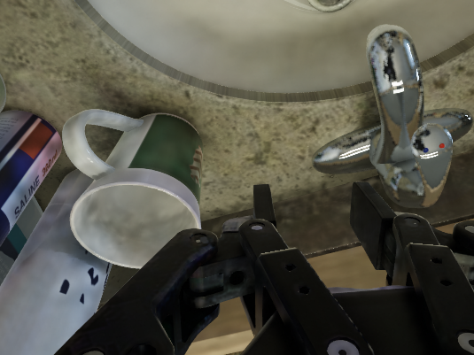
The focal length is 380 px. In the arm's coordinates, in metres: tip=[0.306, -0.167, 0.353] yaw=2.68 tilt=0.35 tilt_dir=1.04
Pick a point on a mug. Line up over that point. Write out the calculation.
Mug: pixel (135, 209)
Spot straight below the gripper: (272, 0)
Gap right in the image ≈ -0.126 m
Gap up in the image ≈ -0.125 m
Image right, in the arm's axes = (cos(yaw), sin(yaw)) = (cos(2.68), sin(2.68)) = (-0.895, 0.445)
Image up, in the arm's axes = (-sin(yaw), cos(yaw)) = (-0.445, -0.895)
Move = gap right * image right + gap up * image up = -0.126 * (-0.895, 0.445) + (-0.125) * (-0.445, -0.895) = (0.168, 0.056) m
New position = tip + move = (0.306, -0.167) + (0.168, 0.056) = (0.474, -0.111) m
Length of the move = sqrt(0.168^2 + 0.056^2) = 0.177 m
Lined up to begin with (within 0.02 m)? 0.177 >= 0.02, so no
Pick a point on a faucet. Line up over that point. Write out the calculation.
Faucet: pixel (373, 143)
Spot straight below the gripper: (272, 0)
Gap right in the image ≈ 0.089 m
Gap up in the image ≈ -0.082 m
Image right, in the arm's axes = (cos(yaw), sin(yaw)) = (cos(2.68), sin(2.68)) = (-0.895, 0.445)
Image up, in the arm's axes = (-sin(yaw), cos(yaw)) = (-0.445, -0.895)
Move = gap right * image right + gap up * image up = 0.089 * (-0.895, 0.445) + (-0.082) * (-0.445, -0.895) = (-0.043, 0.113) m
New position = tip + move = (0.306, -0.167) + (-0.043, 0.113) = (0.263, -0.054) m
Length of the move = sqrt((-0.043)^2 + 0.113^2) = 0.121 m
Lined up to begin with (within 0.02 m)? 0.121 >= 0.02, so no
